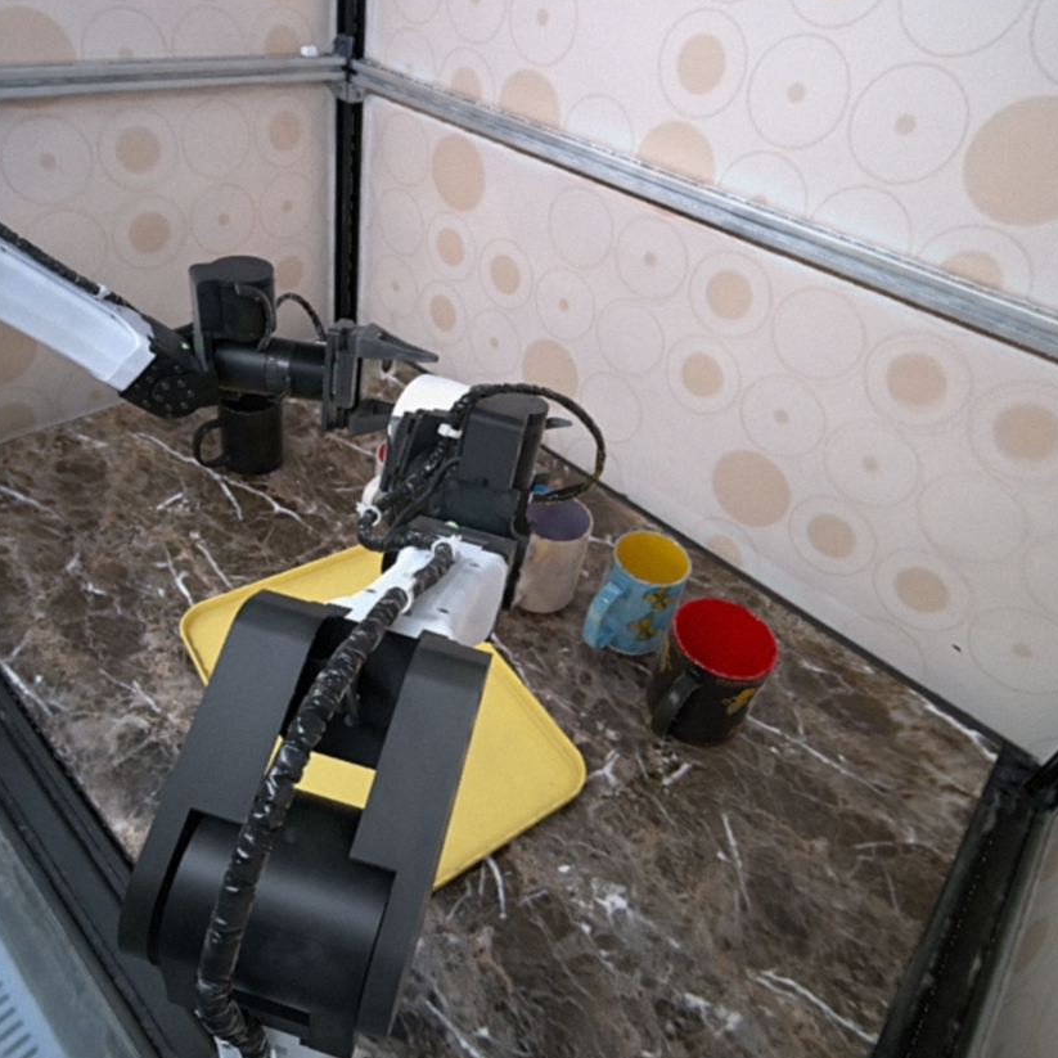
1. Identify whichever of the blue mug at (633, 625) and the black mug at (264, 426) lies farther from the camera.
the black mug
2. Let me know whether the large black mug at (719, 680) exceeds 0.08 meters in width. True or false?
true
3. I'm curious how long the large black mug at (719, 680) is. (Unit: meters)
0.150 meters
4. Tell me the distance from the camera to the large black mug at (719, 680). (Unit: meters)
0.732 meters
5. Estimate the distance that separates the black mug at (264, 426) and the large black mug at (719, 680). (Unit: meters)
0.614 meters
